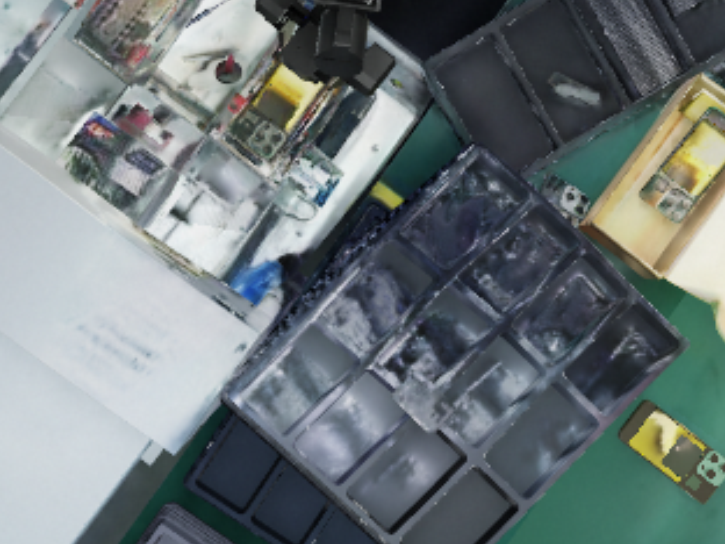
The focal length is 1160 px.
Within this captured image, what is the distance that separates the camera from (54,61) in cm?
160.3

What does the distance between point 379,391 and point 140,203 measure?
0.394 metres

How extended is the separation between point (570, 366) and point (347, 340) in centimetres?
28.1

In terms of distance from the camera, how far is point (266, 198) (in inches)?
63.94

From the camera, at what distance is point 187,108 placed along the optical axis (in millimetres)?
1621

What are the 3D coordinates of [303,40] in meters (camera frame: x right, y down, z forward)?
(-0.072, -0.280, 1.408)

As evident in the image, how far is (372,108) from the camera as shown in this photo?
1645 millimetres

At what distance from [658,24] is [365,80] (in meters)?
0.442

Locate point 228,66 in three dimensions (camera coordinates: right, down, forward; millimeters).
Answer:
(-183, -282, 1597)

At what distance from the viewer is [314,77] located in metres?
1.407

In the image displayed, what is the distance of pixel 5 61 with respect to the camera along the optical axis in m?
1.613

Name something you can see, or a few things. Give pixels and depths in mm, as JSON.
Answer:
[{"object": "dark grey parts tray", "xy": [503, 115], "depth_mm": 1602}]

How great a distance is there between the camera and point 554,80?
1.596m

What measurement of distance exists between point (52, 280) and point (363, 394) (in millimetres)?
402

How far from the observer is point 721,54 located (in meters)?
1.586
